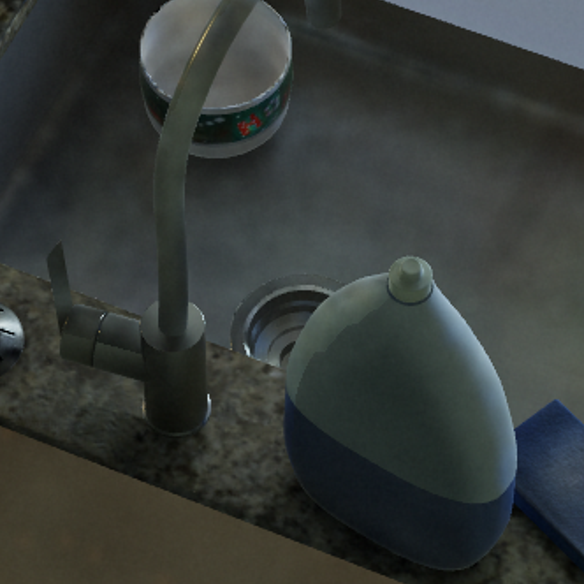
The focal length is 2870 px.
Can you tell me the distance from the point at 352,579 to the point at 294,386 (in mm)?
947

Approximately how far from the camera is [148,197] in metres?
2.243

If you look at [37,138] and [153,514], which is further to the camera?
[153,514]

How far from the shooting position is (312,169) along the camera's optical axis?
2259 mm

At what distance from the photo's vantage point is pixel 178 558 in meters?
2.736

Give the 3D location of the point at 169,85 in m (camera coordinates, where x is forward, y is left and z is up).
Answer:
(2.284, 0.097, 0.165)

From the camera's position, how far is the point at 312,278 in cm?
220.1

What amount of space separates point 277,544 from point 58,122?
62.1 cm

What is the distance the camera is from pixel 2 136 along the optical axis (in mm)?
2201

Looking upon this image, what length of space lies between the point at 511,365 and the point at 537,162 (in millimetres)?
189

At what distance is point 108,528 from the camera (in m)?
2.753

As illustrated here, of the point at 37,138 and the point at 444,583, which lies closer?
the point at 444,583

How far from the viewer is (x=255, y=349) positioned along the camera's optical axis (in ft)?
7.208

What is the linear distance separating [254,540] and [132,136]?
0.601m

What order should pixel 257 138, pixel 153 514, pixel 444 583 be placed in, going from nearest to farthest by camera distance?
pixel 444 583 → pixel 257 138 → pixel 153 514

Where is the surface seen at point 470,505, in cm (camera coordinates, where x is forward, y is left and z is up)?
(178.3, -11.1, -13.2)

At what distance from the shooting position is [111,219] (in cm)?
223.1
